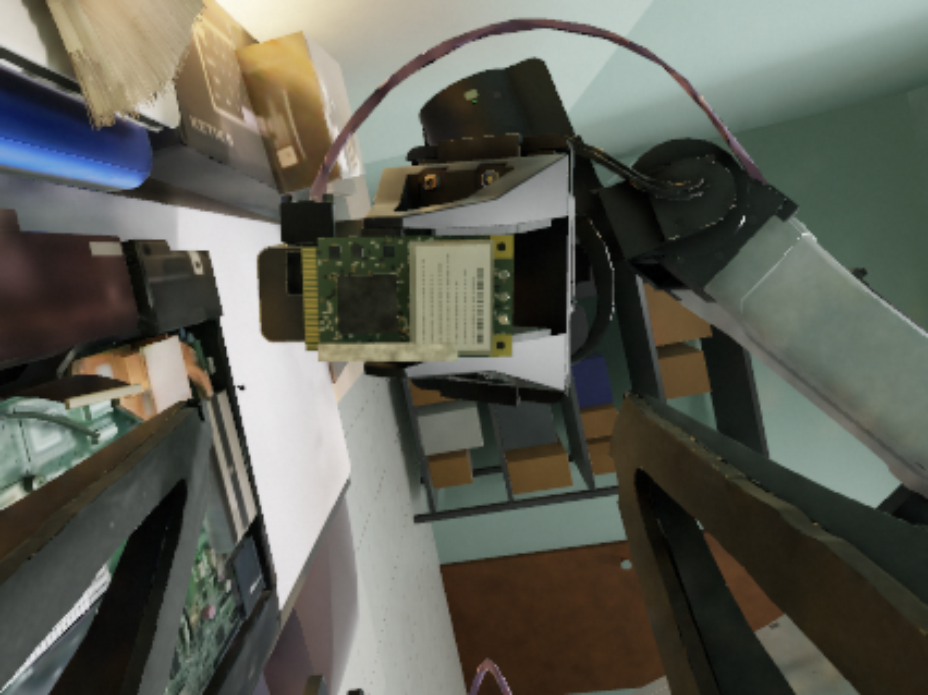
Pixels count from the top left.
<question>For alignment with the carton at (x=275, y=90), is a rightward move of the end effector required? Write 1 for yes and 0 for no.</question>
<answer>0</answer>
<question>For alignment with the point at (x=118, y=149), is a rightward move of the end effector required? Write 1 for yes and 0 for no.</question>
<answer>0</answer>
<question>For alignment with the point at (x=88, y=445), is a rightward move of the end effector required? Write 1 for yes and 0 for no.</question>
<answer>0</answer>
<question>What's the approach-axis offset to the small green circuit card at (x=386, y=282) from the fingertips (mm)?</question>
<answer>37</answer>
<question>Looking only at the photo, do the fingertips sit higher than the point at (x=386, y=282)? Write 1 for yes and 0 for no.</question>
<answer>0</answer>
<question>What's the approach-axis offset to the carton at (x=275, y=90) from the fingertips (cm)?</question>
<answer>34.4</answer>
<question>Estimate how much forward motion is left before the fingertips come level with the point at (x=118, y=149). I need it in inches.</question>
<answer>6.5</answer>
